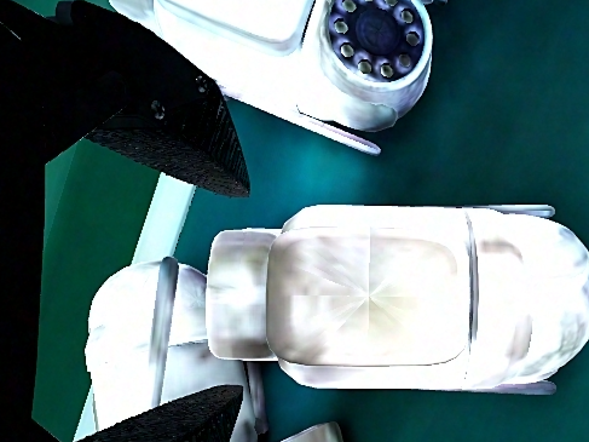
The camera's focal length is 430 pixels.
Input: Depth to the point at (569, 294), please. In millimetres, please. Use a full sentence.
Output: Seen from the camera, the point at (569, 294) lies at a depth of 146 mm.
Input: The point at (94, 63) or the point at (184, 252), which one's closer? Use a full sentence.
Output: Depth-wise, of the point at (184, 252) and the point at (94, 63), the nearer is the point at (94, 63).
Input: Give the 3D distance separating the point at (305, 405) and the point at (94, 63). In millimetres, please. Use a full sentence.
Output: The distance separating the point at (305, 405) and the point at (94, 63) is roughly 238 mm.
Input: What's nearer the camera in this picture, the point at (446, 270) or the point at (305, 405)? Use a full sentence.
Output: Between the point at (446, 270) and the point at (305, 405), the one more in the foreground is the point at (446, 270).
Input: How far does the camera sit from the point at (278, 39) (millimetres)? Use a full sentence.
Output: The point at (278, 39) has a depth from the camera of 223 mm.
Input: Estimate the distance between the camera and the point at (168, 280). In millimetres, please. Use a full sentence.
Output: The point at (168, 280) is at a depth of 235 mm.
